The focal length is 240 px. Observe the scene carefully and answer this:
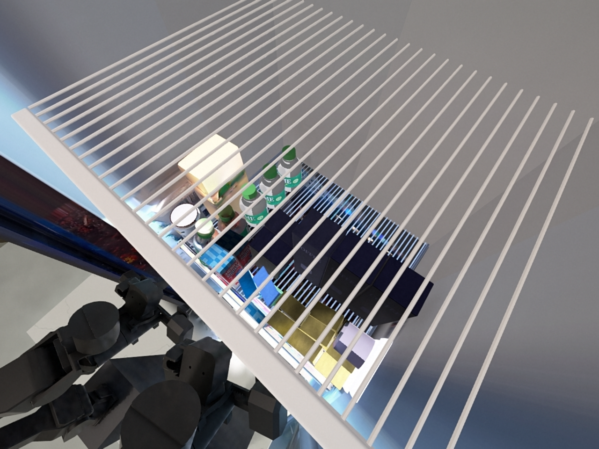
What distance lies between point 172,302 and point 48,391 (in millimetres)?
613

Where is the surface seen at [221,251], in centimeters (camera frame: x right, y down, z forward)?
(-13.8, 4.8, 42.3)

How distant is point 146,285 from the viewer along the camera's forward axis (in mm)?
433

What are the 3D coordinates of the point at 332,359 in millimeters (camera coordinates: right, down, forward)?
(52, 209, 372)

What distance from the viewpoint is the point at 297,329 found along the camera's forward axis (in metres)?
0.398

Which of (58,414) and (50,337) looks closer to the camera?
(50,337)

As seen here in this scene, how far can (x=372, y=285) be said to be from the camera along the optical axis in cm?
30.7

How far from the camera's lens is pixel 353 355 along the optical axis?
13.33 inches

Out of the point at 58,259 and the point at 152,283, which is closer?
the point at 152,283

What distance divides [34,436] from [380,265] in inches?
27.27

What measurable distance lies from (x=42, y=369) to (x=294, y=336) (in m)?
0.362

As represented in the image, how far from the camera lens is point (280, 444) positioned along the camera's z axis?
2.435 ft

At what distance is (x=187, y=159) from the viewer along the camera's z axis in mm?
415

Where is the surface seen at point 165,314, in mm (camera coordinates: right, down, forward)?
(-260, 174, 467)

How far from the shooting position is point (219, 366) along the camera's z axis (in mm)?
276

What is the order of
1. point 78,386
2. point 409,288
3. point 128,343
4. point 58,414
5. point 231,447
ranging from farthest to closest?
point 231,447, point 78,386, point 58,414, point 128,343, point 409,288

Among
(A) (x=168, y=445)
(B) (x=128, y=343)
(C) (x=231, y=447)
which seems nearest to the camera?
(A) (x=168, y=445)

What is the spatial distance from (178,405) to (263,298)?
0.176m

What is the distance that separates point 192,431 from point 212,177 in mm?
339

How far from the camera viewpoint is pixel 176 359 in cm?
27.8

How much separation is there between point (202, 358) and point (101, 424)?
0.591 meters

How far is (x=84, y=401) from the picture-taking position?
512 mm

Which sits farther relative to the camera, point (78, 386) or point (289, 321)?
point (78, 386)
